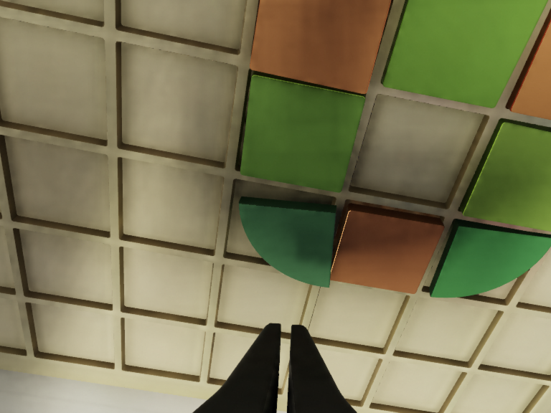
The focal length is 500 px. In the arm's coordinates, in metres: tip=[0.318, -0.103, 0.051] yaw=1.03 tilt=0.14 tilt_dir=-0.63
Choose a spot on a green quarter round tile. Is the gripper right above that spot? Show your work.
Green quarter round tile: at (291, 246)
Where the gripper would land: (291, 265)
Offset right in the picture ≈ 0.000 m
Offset up in the picture ≈ 0.006 m
Picture right, in the arm's axes = (cos(yaw), sin(yaw)) = (cos(1.03), sin(1.03)) = (0.515, 0.857)
Picture up, in the arm's axes = (-sin(yaw), cos(yaw)) = (-0.857, 0.515)
Move = offset right * picture right + offset up * picture up = 0.000 * (0.515, 0.857) + 0.006 * (-0.857, 0.515) = (-0.005, 0.003) m
New position = tip + move = (0.318, -0.103) + (-0.005, 0.003) = (0.313, -0.100) m
Length of the move = sqrt((-0.005)^2 + 0.003^2) = 0.006 m
Lined up (within 0.02 m)? 0.006 < 0.02, so yes
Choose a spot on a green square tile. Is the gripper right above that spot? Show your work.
Green square tile: at (542, 171)
Where the gripper would land: (291, 265)
Offset right in the picture ≈ 0.060 m
Offset up in the picture ≈ 0.032 m
Picture right, in the arm's axes = (cos(yaw), sin(yaw)) = (cos(1.03), sin(1.03)) = (0.515, 0.857)
Picture up, in the arm's axes = (-sin(yaw), cos(yaw)) = (-0.857, 0.515)
Move = offset right * picture right + offset up * picture up = 0.060 * (0.515, 0.857) + 0.032 * (-0.857, 0.515) = (0.003, 0.068) m
New position = tip + move = (0.318, -0.103) + (0.003, 0.068) = (0.321, -0.035) m
Length of the move = sqrt(0.003^2 + 0.068^2) = 0.068 m
Lined up (within 0.02 m)? 0.068 >= 0.02, so no
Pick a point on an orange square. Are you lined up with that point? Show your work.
Orange square: at (359, 260)
Where the gripper would land: (291, 265)
Offset right in the picture ≈ 0.018 m
Offset up in the picture ≈ 0.001 m
Picture right, in the arm's axes = (cos(yaw), sin(yaw)) = (cos(1.03), sin(1.03)) = (0.515, 0.857)
Picture up, in the arm's axes = (-sin(yaw), cos(yaw)) = (-0.857, 0.515)
Move = offset right * picture right + offset up * picture up = 0.018 * (0.515, 0.857) + 0.001 * (-0.857, 0.515) = (0.008, 0.016) m
New position = tip + move = (0.318, -0.103) + (0.008, 0.016) = (0.326, -0.087) m
Length of the move = sqrt(0.008^2 + 0.016^2) = 0.018 m
Lined up (within 0.02 m)? 0.018 < 0.02, so yes
